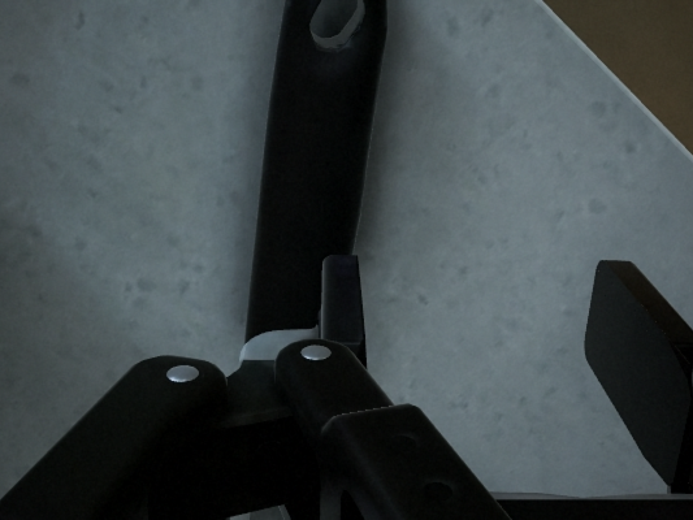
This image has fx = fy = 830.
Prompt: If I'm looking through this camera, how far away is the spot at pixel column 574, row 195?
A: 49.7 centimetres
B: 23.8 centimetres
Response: B

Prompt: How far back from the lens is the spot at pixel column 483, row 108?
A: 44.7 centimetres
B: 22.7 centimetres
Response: B

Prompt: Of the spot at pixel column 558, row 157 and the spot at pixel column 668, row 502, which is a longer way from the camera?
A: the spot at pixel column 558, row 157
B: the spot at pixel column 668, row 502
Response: A

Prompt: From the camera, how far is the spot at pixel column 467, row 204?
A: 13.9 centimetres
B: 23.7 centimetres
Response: B

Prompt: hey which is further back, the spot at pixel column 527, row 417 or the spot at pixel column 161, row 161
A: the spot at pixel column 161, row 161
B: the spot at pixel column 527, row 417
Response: B

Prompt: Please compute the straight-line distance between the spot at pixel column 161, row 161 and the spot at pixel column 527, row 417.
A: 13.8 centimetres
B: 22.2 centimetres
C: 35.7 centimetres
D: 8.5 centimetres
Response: A

